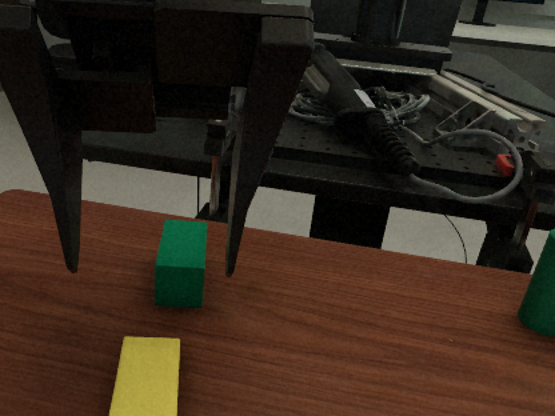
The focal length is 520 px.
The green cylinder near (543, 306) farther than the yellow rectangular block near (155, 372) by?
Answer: ~3.6 inches
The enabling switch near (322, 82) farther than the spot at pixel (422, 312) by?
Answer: ~9.5 inches
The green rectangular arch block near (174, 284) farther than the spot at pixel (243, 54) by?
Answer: ~3.3 inches
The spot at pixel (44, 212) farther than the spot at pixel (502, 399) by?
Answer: ~4.7 inches
